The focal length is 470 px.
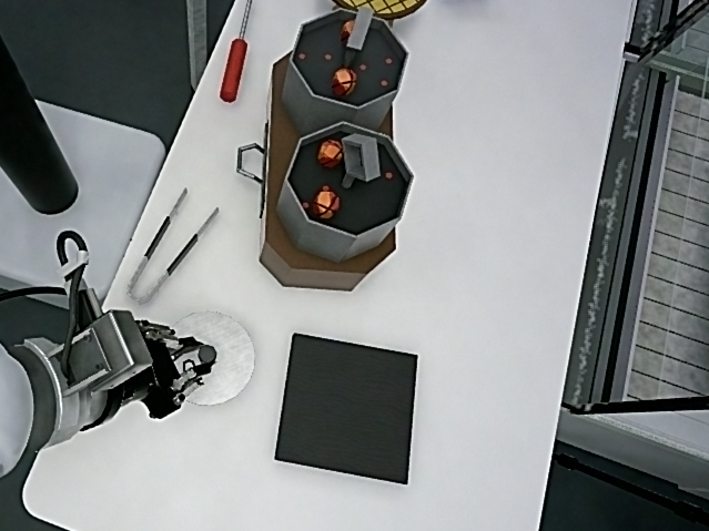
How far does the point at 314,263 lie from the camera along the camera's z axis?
58.2 cm

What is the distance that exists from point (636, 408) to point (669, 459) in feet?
1.243

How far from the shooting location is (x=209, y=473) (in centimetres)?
52.5

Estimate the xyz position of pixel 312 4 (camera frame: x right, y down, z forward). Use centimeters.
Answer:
(-8.8, -40.9, 81.5)

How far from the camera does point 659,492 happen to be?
4.927ft

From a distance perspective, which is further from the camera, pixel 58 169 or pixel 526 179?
pixel 58 169

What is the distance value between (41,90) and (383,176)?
1397 mm

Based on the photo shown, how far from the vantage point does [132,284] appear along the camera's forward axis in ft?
1.852

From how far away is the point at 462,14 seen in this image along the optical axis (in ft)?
2.896

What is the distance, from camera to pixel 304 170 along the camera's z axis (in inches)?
21.75

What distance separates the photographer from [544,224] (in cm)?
78.3

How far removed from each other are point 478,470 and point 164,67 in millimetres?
1509

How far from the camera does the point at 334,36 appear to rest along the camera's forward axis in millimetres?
628

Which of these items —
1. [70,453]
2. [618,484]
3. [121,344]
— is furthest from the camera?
[618,484]

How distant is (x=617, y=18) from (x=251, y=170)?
0.650m

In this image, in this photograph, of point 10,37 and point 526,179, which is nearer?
point 526,179

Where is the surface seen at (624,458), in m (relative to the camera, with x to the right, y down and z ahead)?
(0.635, 0.504, 1.407)
